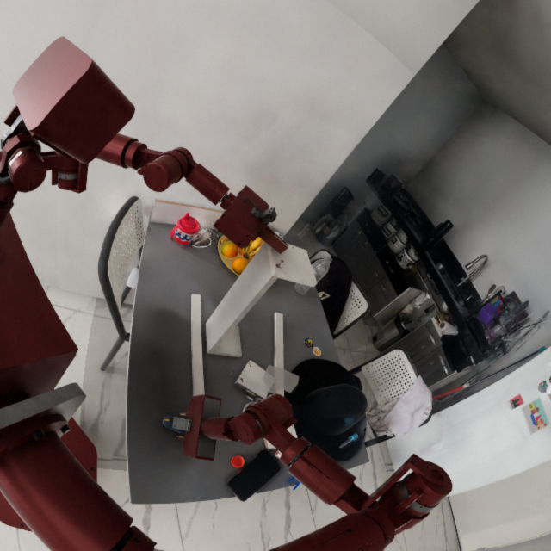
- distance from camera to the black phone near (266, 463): 0.686 m
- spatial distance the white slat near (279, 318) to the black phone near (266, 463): 0.539 m
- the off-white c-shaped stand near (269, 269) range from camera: 0.617 m
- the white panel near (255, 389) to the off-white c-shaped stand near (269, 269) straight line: 0.422 m
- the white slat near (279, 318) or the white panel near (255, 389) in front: the white panel
